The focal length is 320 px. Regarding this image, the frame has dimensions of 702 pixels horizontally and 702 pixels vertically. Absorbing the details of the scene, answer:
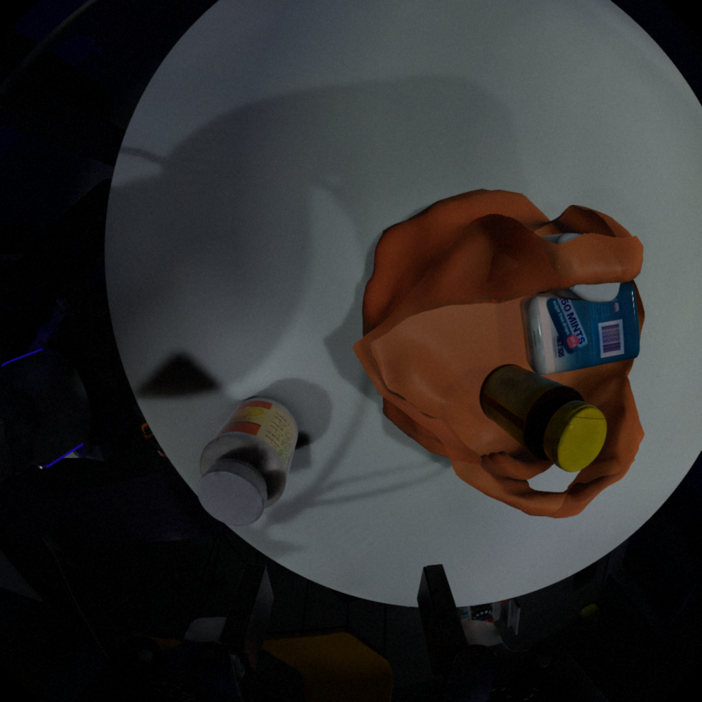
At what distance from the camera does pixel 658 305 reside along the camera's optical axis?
241 millimetres

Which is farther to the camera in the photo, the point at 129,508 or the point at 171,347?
the point at 129,508

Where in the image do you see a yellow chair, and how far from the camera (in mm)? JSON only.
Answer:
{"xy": [322, 668], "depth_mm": 901}

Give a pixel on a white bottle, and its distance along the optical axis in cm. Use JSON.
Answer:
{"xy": [268, 422], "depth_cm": 20.5}

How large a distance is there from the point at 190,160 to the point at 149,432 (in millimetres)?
323

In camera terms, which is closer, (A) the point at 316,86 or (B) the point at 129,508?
(A) the point at 316,86

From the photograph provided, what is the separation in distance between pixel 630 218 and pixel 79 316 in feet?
2.220

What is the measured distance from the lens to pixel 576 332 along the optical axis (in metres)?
0.191

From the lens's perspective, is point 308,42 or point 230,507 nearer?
point 230,507

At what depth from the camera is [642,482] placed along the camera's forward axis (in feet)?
0.957

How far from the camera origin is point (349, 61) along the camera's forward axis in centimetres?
19.0

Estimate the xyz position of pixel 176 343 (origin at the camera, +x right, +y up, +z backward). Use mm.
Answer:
(-140, 6, -234)

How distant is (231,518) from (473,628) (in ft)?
0.461

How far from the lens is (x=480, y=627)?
2.63 inches

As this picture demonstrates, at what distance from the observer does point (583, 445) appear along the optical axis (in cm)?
14.2

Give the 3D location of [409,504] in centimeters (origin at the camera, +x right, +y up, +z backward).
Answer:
(5.4, -14.1, -27.2)

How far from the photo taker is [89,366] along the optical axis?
1.154ft

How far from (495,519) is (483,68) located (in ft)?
1.436

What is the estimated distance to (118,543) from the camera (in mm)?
436
